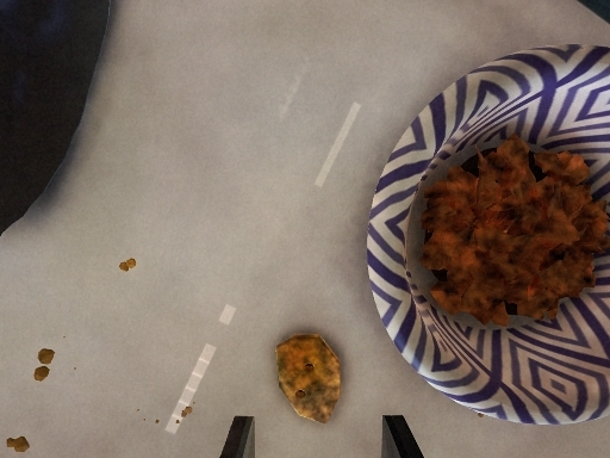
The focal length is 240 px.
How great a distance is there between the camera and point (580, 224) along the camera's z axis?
111mm

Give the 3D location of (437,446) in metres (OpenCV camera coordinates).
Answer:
(0.073, 0.120, 0.133)

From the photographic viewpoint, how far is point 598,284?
11.9 cm

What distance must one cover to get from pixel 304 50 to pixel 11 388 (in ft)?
0.764

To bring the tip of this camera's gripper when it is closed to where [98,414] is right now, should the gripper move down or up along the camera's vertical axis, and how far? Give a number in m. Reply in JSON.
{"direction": "down", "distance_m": 0.022}

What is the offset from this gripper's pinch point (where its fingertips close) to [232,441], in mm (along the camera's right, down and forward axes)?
(-28, -10, -15)

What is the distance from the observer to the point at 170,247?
124 millimetres

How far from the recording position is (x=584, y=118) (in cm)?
10.2

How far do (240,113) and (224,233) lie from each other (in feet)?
0.197

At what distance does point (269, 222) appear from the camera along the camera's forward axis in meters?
0.123

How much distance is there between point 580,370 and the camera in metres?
0.103

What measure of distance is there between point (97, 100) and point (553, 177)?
220 millimetres

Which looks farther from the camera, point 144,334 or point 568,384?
point 144,334

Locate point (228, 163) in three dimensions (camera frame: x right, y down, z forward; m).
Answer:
(-0.039, -0.033, 0.121)

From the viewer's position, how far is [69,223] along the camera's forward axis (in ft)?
0.403

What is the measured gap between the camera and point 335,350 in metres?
0.128

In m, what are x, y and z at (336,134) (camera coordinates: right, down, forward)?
(0.016, -0.047, 0.121)

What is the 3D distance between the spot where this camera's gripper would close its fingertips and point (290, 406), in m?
0.044

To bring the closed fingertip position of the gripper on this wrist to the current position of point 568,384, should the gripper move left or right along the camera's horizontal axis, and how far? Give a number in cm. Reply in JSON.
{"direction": "right", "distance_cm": 10.4}

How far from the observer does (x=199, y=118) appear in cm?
12.0

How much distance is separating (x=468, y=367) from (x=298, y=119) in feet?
0.435

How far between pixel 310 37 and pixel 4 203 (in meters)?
0.164

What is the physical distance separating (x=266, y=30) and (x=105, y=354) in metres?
0.185

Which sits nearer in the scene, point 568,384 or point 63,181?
point 568,384
